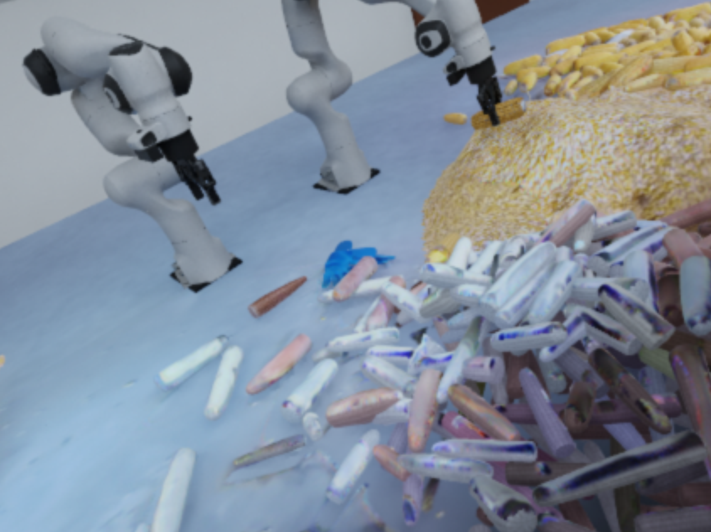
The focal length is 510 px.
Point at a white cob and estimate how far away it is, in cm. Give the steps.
Position in the image: (315, 379)
Endpoints: (284, 418), (336, 362)
Span in the image = √((336 - 284)² + (418 - 362)²) = 76 px
Physical span ≈ 15.3 cm
Depth = focal length · physical span / span in the image = 510 · 15.3 / 76 = 102.7 cm
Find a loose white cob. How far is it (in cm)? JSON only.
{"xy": [229, 376], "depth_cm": 109.3}
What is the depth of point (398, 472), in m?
0.762
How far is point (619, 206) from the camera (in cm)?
116.6
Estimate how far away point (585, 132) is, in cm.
127.6
